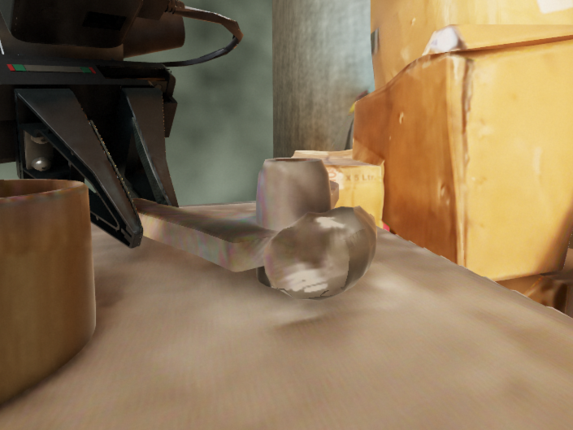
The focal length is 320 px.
Question: Which one is closer to the lens, the large brown carton seen at (449, 161) or the dark metal shift fork seen at (288, 253), in this image? Reply in plain English.
Answer: The dark metal shift fork is the nearer one.

Question: How far from the camera would you say the point at (386, 167) is? Reply in plain English.
Answer: Depth: 773 millimeters.

Question: the depth at the point at (549, 193)? Reply in plain English.
Answer: The camera is 462 millimeters from the point at (549, 193).

Question: Kindly provide the distance between the dark metal shift fork seen at (288, 253) and the point at (6, 343). Reply in plain English.
Answer: Around 67 millimeters, point to point.

Question: Depth estimate for the point at (434, 15), please. Reply in plain English.
Answer: Maybe 634 millimeters.

Question: How far away from the viewer does the point at (6, 343) sit? Reply in plain English.
Answer: It's roughly 85 millimeters from the lens.

